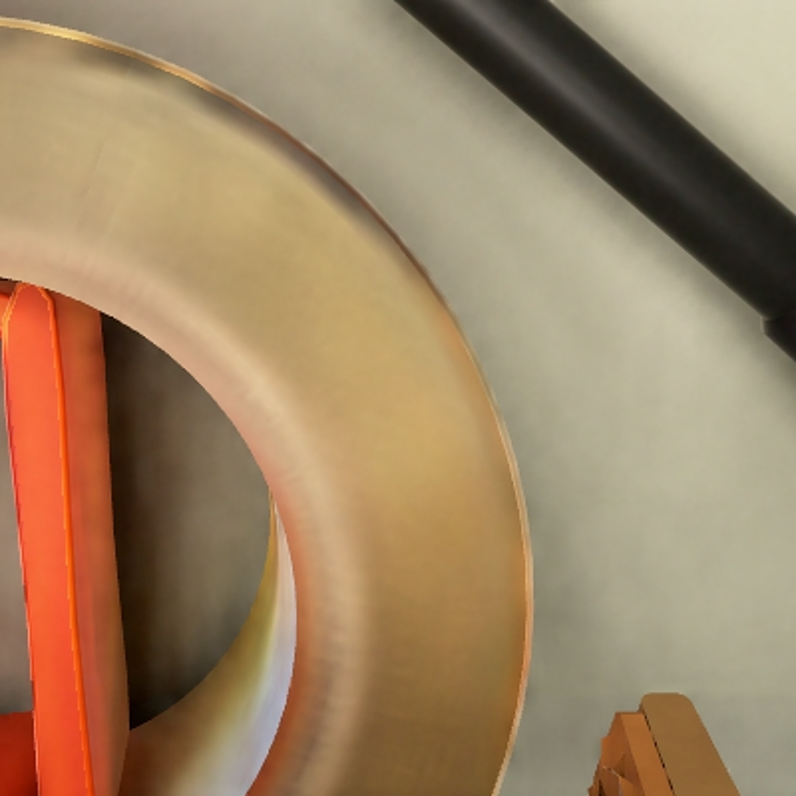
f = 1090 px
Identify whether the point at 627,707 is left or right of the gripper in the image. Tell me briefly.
Looks like right.

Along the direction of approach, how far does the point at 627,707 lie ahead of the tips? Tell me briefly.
About 5.1 cm along the axis.

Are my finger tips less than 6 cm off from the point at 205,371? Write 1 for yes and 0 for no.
1

